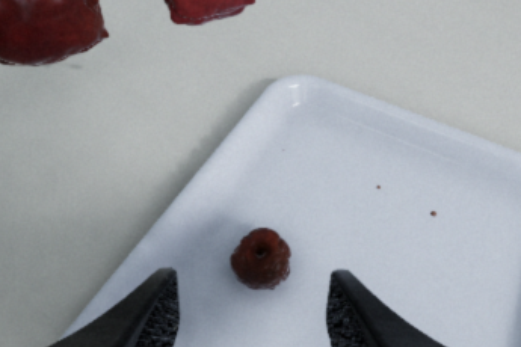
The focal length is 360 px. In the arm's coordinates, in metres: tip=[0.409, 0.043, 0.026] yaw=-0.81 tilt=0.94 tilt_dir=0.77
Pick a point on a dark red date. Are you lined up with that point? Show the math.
Dark red date: pixel (257, 261)
Going straight down, the gripper lands at: (255, 324)
Gap right in the picture: about 0.001 m
Gap up in the picture: about 0.021 m
Picture right, in the arm's axes = (cos(yaw), sin(yaw)) = (cos(-0.81), sin(-0.81)) = (0.689, -0.724)
Picture up, in the arm's axes = (-sin(yaw), cos(yaw)) = (0.724, 0.689)
Move = gap right * picture right + gap up * picture up = 0.001 * (0.689, -0.724) + 0.021 * (0.724, 0.689) = (0.016, 0.014) m
New position = tip + move = (0.409, 0.043) + (0.016, 0.014) = (0.425, 0.057) m
Length of the move = sqrt(0.016^2 + 0.014^2) = 0.021 m
Lined up (within 0.02 m)? 0.021 >= 0.02, so no
